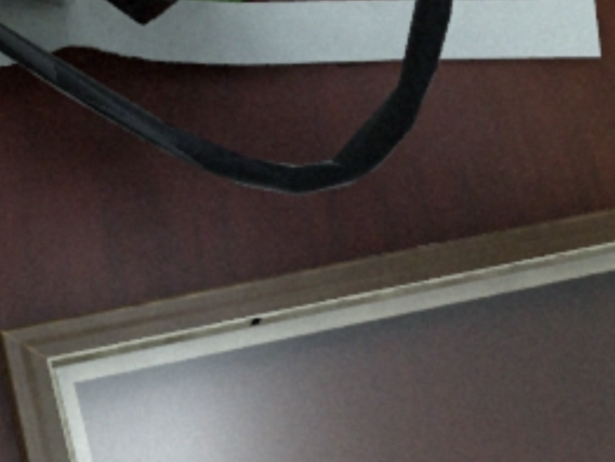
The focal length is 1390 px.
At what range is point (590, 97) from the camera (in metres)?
0.546

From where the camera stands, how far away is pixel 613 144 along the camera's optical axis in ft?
1.762

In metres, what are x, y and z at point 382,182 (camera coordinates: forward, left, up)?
(0.511, -0.027, 0.018)

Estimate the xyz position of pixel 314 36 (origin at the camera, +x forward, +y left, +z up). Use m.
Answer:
(0.527, -0.003, 0.074)

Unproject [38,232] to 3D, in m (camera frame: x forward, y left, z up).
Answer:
(0.476, 0.093, 0.000)

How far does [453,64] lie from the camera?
541 mm

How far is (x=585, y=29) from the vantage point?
1.817 feet

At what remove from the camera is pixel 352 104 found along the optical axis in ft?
1.720

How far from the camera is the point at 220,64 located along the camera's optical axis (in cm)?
52.2

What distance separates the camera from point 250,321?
452mm

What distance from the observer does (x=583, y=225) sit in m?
0.490

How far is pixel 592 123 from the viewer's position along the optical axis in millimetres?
540
